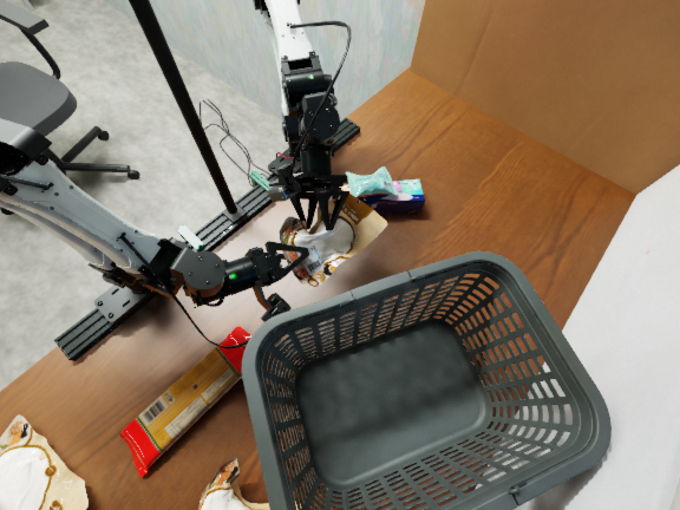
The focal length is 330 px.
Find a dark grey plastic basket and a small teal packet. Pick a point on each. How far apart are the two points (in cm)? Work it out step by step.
Dark grey plastic basket: pixel (392, 413), depth ~ 64.3 cm
Small teal packet: pixel (367, 187), depth ~ 78.9 cm
Offset in the image plane ~ 47.5 cm
Depth offset = 78.9 - 64.3 = 14.6 cm
Straight-line distance = sqrt(offset in the image plane**2 + depth offset**2) = sqrt(47.5**2 + 14.6**2) = 49.7 cm
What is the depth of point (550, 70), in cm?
86.9
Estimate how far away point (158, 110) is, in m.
2.013
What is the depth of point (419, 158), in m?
0.969
